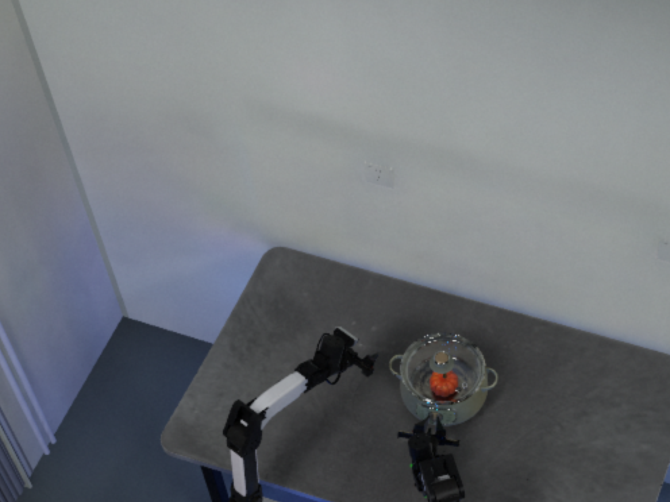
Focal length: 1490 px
- Is the clear glass lid seen at [441, 355] further back in the scene than the spot at [97, 220]? Format: JSON
- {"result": false}
- From the camera, how far is the spot at [473, 116], in metres? Format: JSON
- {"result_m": 3.82}
- Is the pale green pot seen at [443, 413] more distant from the camera than 6 metres? Format: JSON
- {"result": false}
- What depth does the camera see the spot at [627, 340] at, in metres? Format: JSON
- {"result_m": 4.34}
- what is distance between the clear glass lid seen at [441, 355] and the pale green pot seen at [443, 413]
Measure in metres. Format: JSON
- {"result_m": 0.16}
- The spot at [24, 423] — depth, in metres? Format: JSON
- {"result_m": 4.97}
- please estimate depth for the spot at [420, 284]
Measure in metres. Format: JSON
- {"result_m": 4.53}
